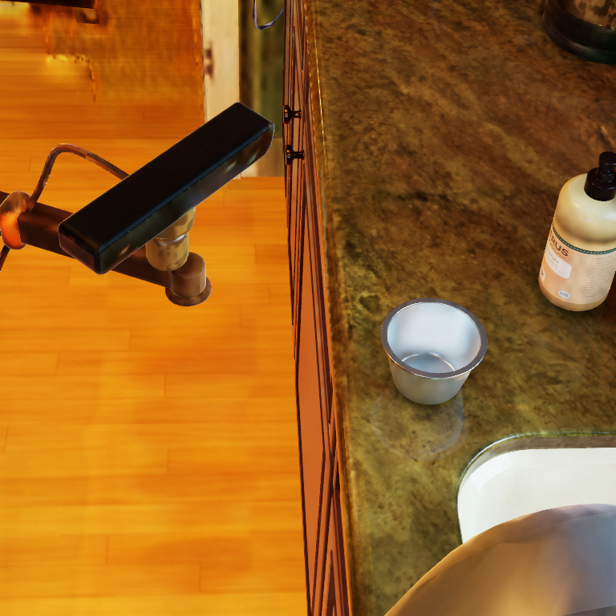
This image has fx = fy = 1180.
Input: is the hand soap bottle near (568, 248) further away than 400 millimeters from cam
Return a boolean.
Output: true
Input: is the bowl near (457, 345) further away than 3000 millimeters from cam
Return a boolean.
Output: false
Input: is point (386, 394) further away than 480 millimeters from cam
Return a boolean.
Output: true
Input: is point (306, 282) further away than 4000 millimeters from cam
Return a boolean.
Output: false
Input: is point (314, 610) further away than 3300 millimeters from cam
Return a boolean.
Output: false
